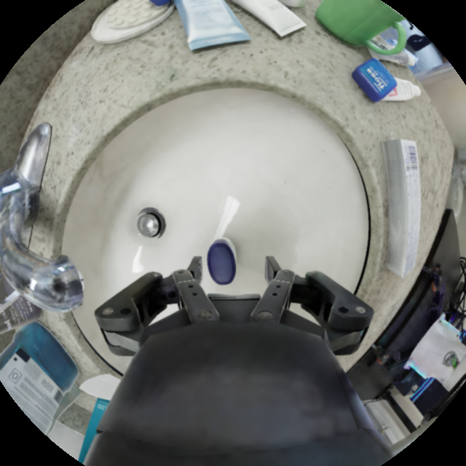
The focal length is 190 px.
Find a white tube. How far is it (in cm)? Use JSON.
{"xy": [287, 26], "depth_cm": 9.6}
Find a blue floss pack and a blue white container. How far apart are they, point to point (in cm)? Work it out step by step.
Blue floss pack: at (375, 82), depth ≈ 10.7 cm
Blue white container: at (225, 260), depth ≈ 22.9 cm
Difference in the image plane ≈ 23.5 cm
Depth difference = 22.9 - 10.7 = 12.2 cm
Distance = √(difference in the image plane² + depth difference²) = √(23.5² + 12.2²) = 26.5 cm
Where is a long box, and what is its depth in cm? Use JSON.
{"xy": [403, 203], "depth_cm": 13.3}
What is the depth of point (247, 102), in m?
0.169
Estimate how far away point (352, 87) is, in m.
0.124
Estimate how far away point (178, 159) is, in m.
0.246
